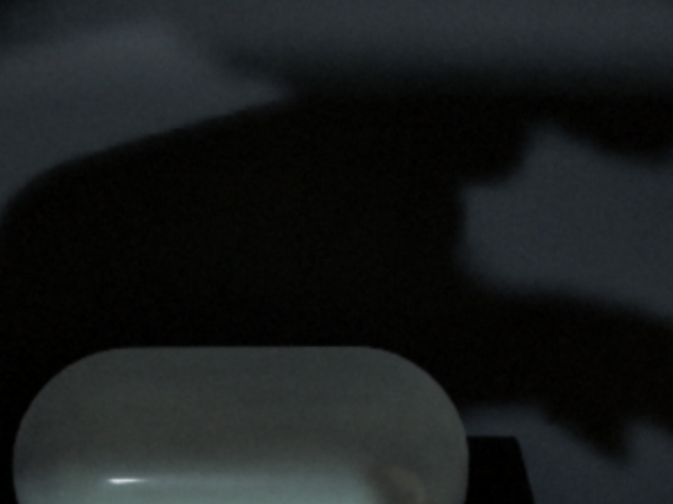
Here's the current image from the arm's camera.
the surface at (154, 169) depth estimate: 9.6 centimetres
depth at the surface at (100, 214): 9.8 centimetres
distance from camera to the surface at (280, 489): 8.2 centimetres
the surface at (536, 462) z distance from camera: 13.6 centimetres
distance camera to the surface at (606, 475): 13.6 centimetres
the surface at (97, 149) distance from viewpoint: 9.1 centimetres
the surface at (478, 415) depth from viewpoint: 13.1 centimetres
